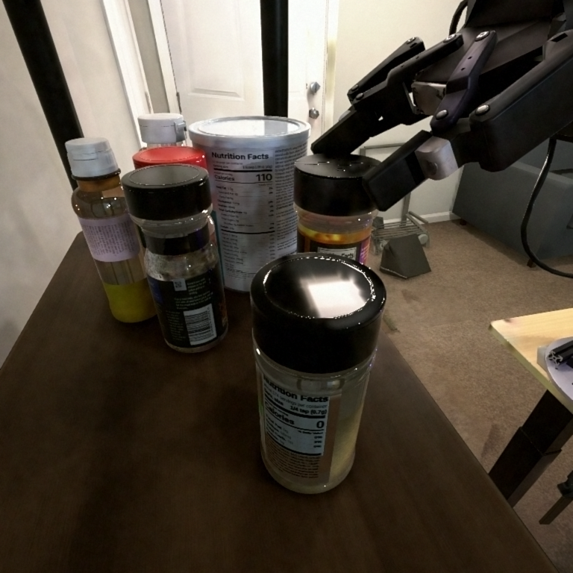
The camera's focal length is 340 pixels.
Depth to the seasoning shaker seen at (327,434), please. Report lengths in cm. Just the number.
14.9

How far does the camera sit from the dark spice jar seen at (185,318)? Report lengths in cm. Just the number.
24.1

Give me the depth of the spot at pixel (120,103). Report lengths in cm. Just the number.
123.0

